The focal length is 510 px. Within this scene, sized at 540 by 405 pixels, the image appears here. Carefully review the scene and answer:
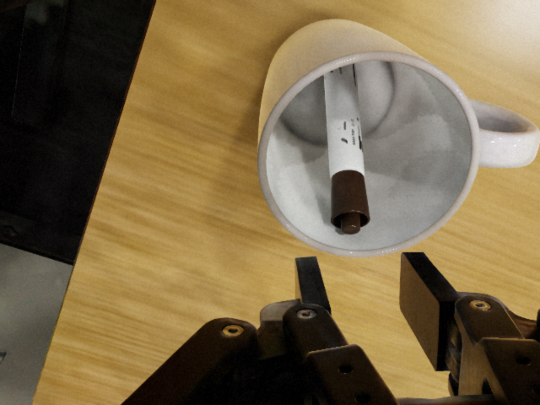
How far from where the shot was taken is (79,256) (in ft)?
1.215

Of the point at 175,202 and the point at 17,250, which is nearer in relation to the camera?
the point at 175,202

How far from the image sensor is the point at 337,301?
395 mm

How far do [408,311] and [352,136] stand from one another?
108mm

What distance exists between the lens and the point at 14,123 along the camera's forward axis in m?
1.143

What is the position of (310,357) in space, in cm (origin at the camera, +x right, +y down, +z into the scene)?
(0.8, 3.1, 10.2)

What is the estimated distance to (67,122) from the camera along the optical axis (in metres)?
1.144

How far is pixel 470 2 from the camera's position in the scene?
11.64 inches

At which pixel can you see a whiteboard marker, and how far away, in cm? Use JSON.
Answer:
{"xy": [336, 83], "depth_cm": 26.6}

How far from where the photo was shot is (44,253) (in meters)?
1.190

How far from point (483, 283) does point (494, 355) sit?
31.6 centimetres

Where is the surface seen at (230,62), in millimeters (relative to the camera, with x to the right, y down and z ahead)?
(-24, -84, 308)

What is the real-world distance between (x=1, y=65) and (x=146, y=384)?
1.167m

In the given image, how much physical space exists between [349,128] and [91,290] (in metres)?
0.241

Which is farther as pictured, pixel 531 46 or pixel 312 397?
pixel 531 46

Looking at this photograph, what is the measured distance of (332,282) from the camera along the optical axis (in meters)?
0.386

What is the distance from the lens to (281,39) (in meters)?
0.303

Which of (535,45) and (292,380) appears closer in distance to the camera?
(292,380)
